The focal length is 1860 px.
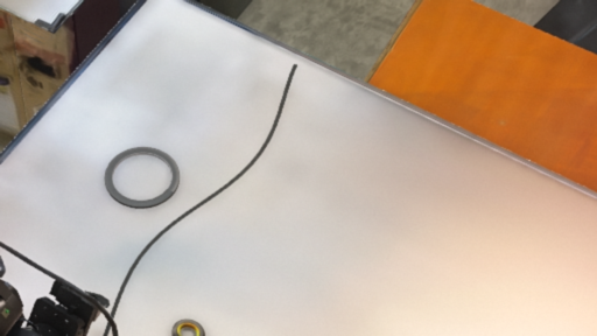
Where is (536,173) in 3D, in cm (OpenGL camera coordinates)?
(31.2, -0.7, -242.9)

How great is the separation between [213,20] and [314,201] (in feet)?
1.105

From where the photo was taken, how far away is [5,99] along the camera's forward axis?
3.774 m

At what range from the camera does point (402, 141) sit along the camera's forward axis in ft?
8.058

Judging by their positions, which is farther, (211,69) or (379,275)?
(211,69)

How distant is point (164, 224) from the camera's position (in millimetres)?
2367

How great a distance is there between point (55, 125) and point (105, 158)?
8.8 centimetres

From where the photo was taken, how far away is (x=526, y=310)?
230.1 cm

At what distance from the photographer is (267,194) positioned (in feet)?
7.873

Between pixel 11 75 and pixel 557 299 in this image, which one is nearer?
pixel 557 299

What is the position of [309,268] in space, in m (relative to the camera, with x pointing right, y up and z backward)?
(0.014, -0.127, -2.331)

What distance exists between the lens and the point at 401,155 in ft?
8.012

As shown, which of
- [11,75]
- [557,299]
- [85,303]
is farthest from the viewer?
[11,75]

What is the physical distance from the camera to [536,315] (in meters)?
2.297

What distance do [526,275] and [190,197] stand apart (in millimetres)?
440

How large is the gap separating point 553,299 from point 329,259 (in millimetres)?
284

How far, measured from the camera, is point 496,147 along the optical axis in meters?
2.449
